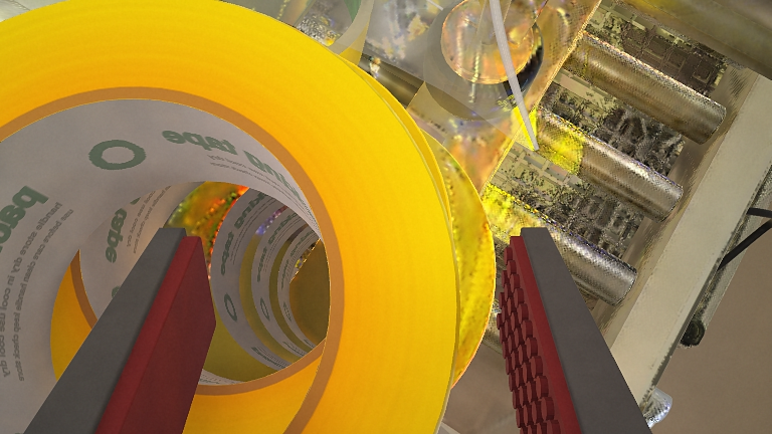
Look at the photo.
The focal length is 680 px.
How far is pixel [225, 26] from the end effector fingertips, in cm? Round it. Leave out the unit.
5
How far forward along the gripper's pointing direction does pixel [122, 160] sit relative to the gripper's fingertips, in cm? Round it. Leave out the unit.
4
Lateral offset, tool tip to pixel [271, 360], in cm? Round it. Leave out the unit. Positive means right.
-4
Would the tool's pointing direction hit within 2.2 cm of pixel [122, 160]?
No.
Moving forward 10 cm along where it's aimed, does the hand stay short of pixel [271, 360]?
No.
